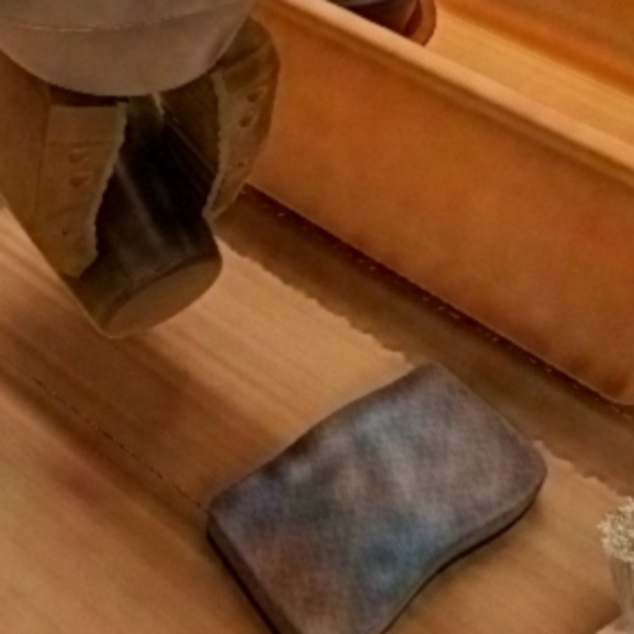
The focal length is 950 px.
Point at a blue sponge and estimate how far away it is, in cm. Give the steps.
Position in the image: (348, 506)
Opposite edges: (316, 423), (433, 580)
Apparent size = √((433 − 316)² + (580 − 423)²) = 196 px
Physical size ≈ 6.7 cm
Distance = focal length × physical size / apparent size = 950 × 6.7 / 196 = 32.5 cm
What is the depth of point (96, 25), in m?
0.210
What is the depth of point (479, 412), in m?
0.368
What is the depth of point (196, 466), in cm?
35.8
